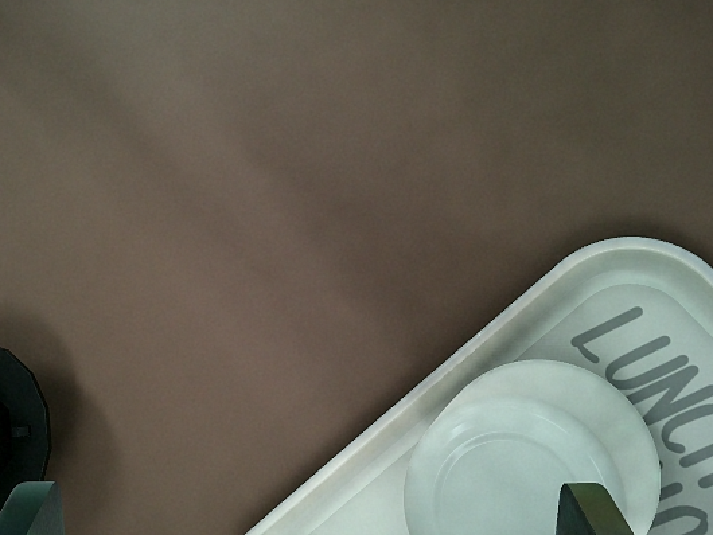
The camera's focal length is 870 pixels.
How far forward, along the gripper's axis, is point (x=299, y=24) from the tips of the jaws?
23.2 centimetres
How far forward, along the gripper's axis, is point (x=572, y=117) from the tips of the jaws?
18.0 centimetres
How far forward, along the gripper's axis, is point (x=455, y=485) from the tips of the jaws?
6.8 centimetres
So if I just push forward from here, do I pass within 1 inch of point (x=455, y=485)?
No
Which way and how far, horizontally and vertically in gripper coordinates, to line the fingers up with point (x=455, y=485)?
3.9 centimetres right, 3.5 centimetres down
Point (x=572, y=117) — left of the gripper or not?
No
